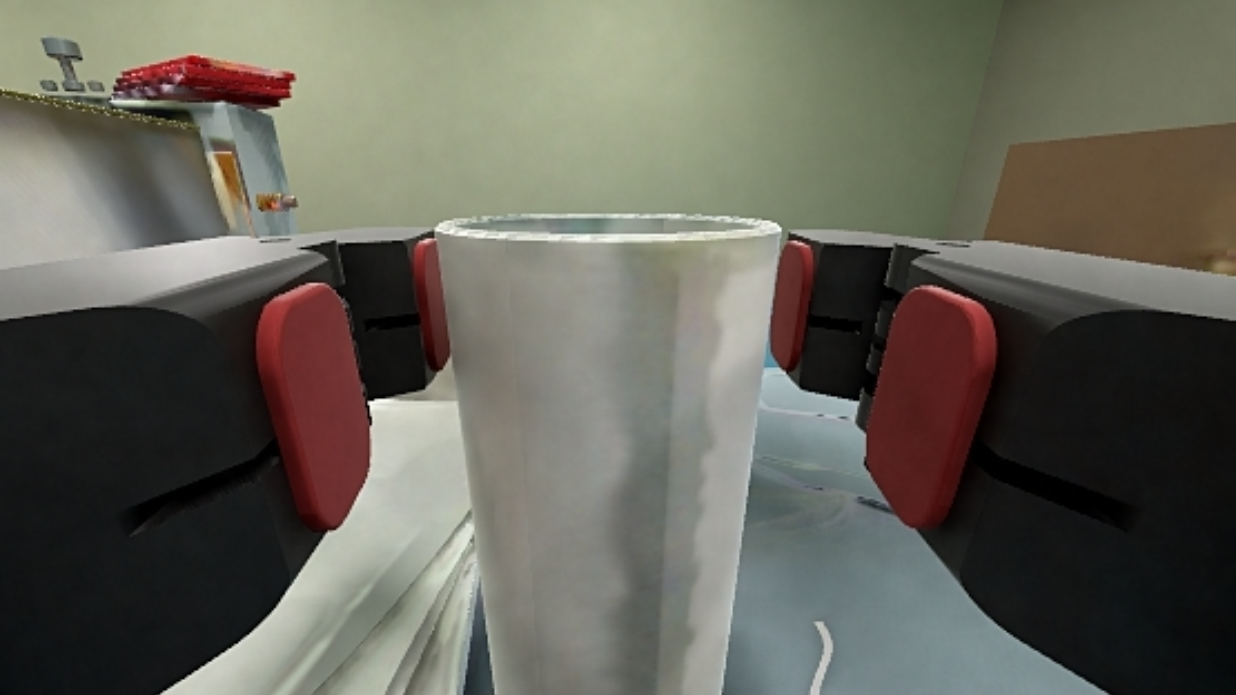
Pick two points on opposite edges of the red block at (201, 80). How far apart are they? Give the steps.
Actual span ≈ 12.6 cm
Endpoints: (123, 74), (291, 88)
Apparent span = √((291 − 123)² + (88 − 74)²) = 169 px
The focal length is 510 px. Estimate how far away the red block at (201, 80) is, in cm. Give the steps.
Depth = focal length × actual span / apparent span = 510 × 12.6 / 169 = 38.0 cm
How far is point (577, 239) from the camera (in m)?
0.09
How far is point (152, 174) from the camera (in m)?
0.34
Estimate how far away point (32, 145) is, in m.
0.26
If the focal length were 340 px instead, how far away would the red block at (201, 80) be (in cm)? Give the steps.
Depth = focal length × actual span / apparent span = 340 × 12.6 / 169 = 25.3 cm
